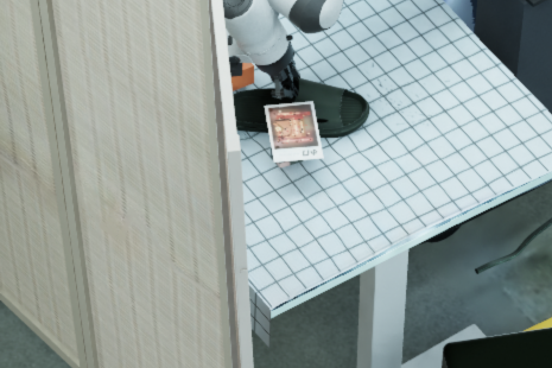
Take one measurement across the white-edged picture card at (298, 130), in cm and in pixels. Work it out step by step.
Physical size ≈ 9.0 cm
Edges: (269, 136), (318, 127)
Size in pixels = √((318 - 269)² + (136 - 127)²) = 50 px
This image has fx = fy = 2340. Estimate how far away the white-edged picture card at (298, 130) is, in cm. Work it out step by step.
Depth = focal length · physical size / size in pixels = 2340 · 9.0 / 50 = 421.2 cm
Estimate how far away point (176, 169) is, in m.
3.978
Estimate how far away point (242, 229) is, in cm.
318.1
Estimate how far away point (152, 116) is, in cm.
393.5
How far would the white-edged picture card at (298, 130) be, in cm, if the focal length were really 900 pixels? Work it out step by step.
Depth = focal length · physical size / size in pixels = 900 · 9.0 / 50 = 162.0 cm
